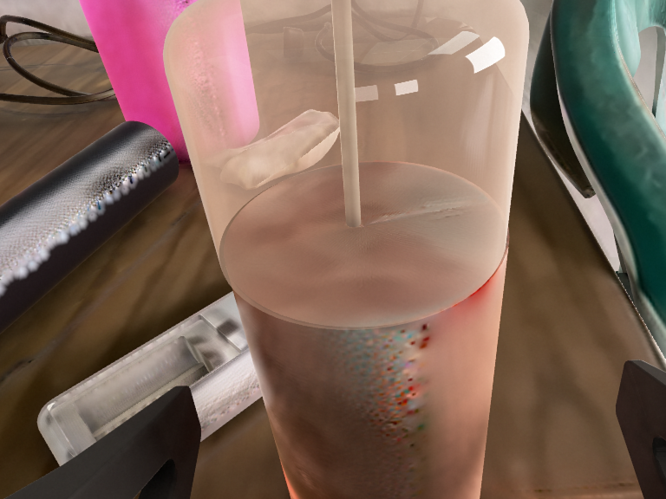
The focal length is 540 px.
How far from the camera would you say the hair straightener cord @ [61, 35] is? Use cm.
In this image, the depth of the hair straightener cord @ [61, 35] is roughly 43.4 centimetres.
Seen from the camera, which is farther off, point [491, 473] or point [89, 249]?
Ranking point [491, 473] and point [89, 249] by depth, the farther comes out as point [89, 249].
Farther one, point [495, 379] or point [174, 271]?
Of the two, point [495, 379] and point [174, 271], the farther is point [174, 271].
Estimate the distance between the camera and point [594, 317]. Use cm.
Judging by eye, point [594, 317] is 19.4 centimetres from the camera.
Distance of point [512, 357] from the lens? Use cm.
In this image, the depth of point [512, 357] is roughly 18.3 centimetres.
